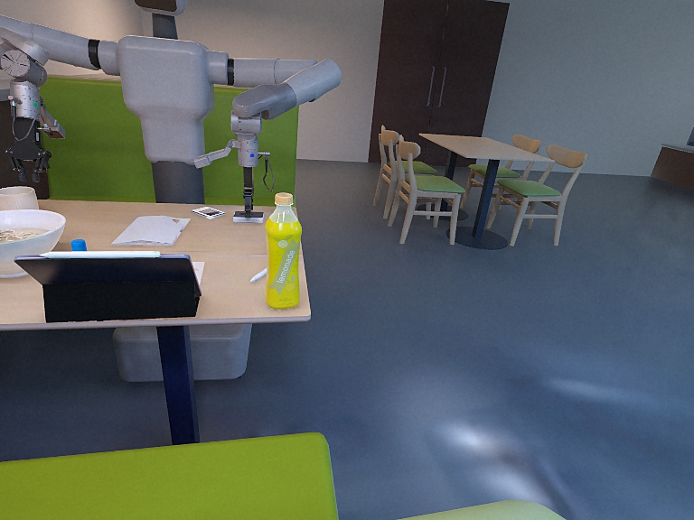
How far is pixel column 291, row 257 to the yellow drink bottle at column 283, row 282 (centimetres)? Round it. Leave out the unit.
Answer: 5
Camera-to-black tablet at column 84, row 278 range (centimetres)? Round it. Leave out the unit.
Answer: 69
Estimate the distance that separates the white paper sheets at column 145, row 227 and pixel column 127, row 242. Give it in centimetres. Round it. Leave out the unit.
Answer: 9
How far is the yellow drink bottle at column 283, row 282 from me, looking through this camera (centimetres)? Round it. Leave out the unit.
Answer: 78
